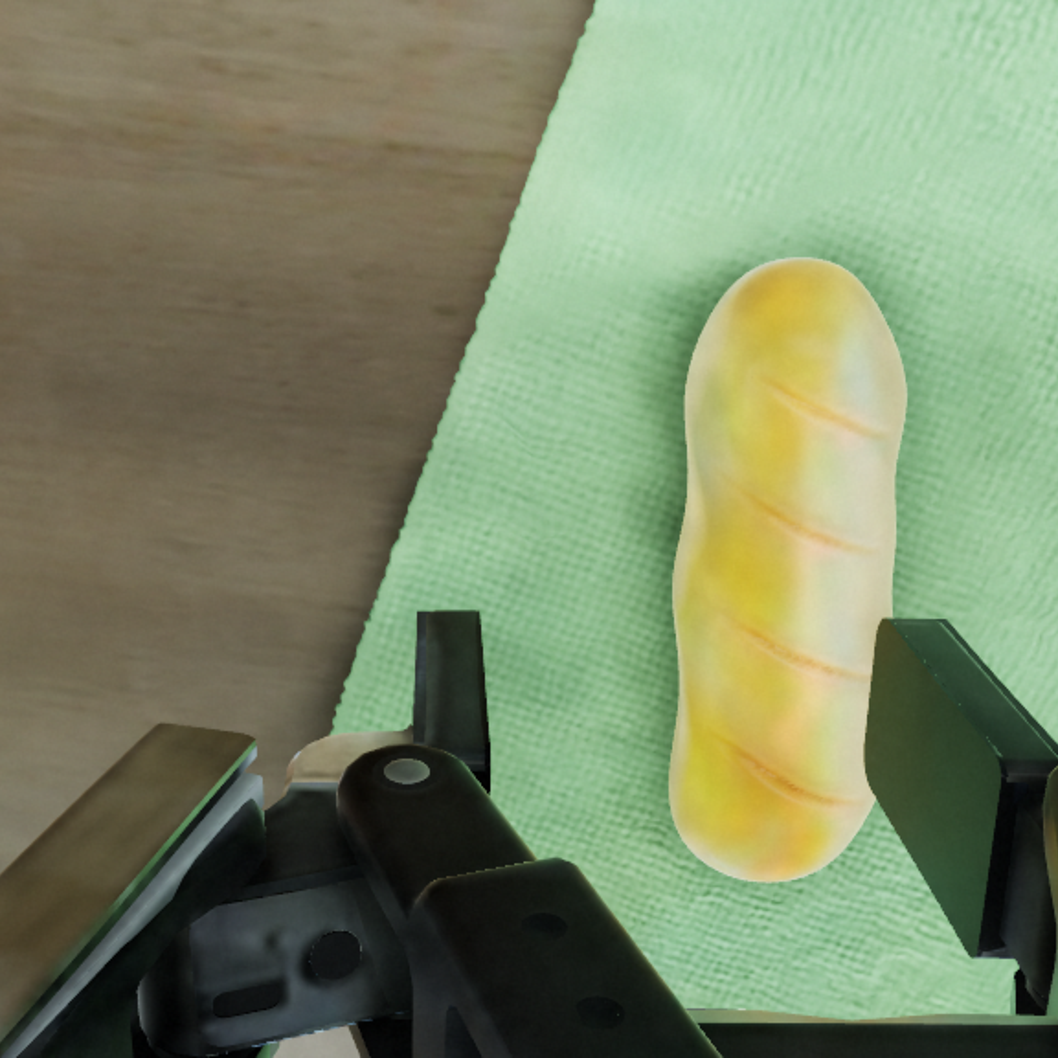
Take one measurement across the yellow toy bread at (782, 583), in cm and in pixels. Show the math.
Real span ≈ 9.6 cm
Edges: (763, 881), (805, 257)
Span in pixels = sqrt((805 - 763)^2 + (881 - 257)^2) = 625 px
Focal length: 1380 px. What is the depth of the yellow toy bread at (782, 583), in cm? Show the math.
Depth = focal length * real span / span in pixels = 1380 * 9.6 / 625 = 21.2 cm
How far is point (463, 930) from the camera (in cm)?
9.2
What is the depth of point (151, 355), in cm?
21.6
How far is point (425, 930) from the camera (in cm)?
9.8
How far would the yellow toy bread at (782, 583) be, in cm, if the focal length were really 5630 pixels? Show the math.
Depth = focal length * real span / span in pixels = 5630 * 9.6 / 625 = 86.5 cm
